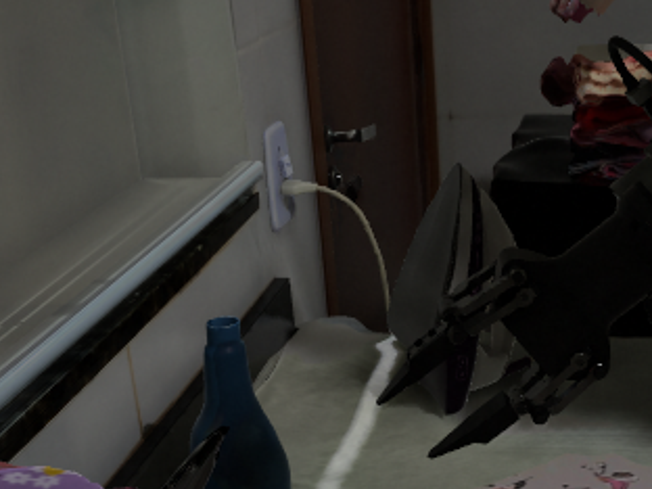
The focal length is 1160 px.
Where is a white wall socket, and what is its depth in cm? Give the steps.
Pixel: (274, 180)
Edges: (273, 125), (283, 227)
Span in pixels = √((283 - 273)² + (227 - 125)²) = 102 px
True span ≈ 12.0 cm
Depth = focal length · true span / span in pixels = 1160 · 12.0 / 102 = 136.5 cm
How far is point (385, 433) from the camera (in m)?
1.16
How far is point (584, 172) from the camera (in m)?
1.40
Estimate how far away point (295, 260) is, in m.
1.48
